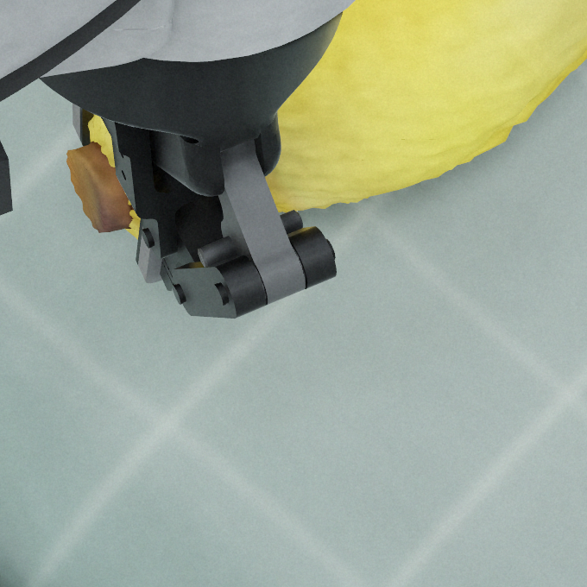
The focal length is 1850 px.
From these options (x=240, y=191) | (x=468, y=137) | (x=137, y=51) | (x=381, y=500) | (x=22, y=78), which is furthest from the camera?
(x=381, y=500)

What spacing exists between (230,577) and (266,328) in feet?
0.238

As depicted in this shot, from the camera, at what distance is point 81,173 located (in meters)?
0.481

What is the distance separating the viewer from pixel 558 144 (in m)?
0.559

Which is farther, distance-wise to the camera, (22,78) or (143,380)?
(143,380)

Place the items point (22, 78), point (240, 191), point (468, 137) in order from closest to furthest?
point (22, 78), point (240, 191), point (468, 137)

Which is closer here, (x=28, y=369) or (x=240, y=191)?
(x=240, y=191)

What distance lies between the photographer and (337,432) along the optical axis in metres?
0.537

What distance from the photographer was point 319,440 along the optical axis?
1.760 feet

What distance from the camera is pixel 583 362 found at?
54.2 centimetres

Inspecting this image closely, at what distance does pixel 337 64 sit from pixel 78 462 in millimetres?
148

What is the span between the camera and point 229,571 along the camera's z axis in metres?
0.535

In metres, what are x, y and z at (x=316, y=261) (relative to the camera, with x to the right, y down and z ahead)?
(0.005, -0.007, 0.398)

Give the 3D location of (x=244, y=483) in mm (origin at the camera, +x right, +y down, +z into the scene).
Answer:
(-14, 55, 536)

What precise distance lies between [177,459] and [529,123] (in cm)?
14.6

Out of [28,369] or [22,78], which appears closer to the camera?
[22,78]

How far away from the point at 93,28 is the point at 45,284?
30.9cm

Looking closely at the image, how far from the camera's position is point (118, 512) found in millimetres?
540

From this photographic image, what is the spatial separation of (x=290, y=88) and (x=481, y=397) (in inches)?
7.31

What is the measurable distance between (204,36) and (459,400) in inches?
9.48

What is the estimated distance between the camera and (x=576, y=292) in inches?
21.52

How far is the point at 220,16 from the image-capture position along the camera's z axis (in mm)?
312

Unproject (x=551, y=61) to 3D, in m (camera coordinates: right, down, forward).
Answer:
(0.069, -0.062, 0.492)
